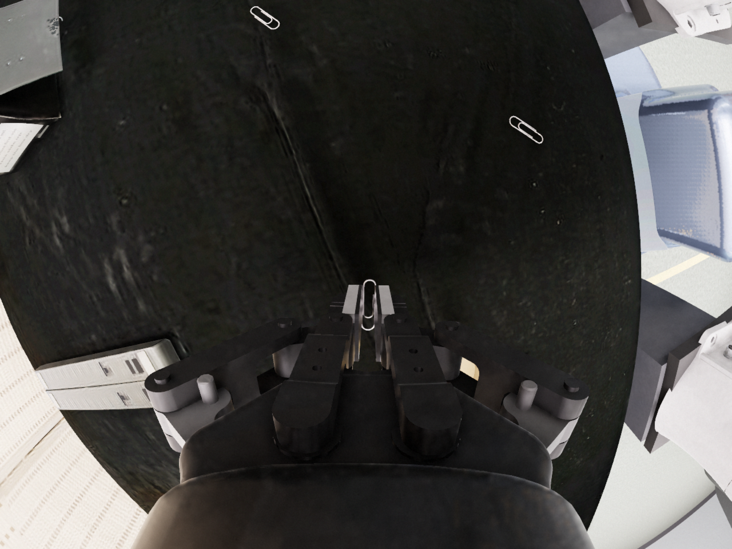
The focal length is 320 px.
- Identify whichever of the point at (280, 315) and the point at (376, 398) lies farther from the camera.
- the point at (280, 315)
- What is the Euclidean distance between the point at (638, 262) and the point at (522, 288)? Round it. Write numbers in words.
- five inches
- The point at (280, 315) is how far from the point at (376, 398)? Round it. Write numbers in words.
- six inches
- 10 inches — is the point at (430, 88) closer than that to the camera? Return a boolean.
- true
- Quick one: the point at (118, 508) or the point at (522, 288), which is farther out from the camera?
- the point at (118, 508)
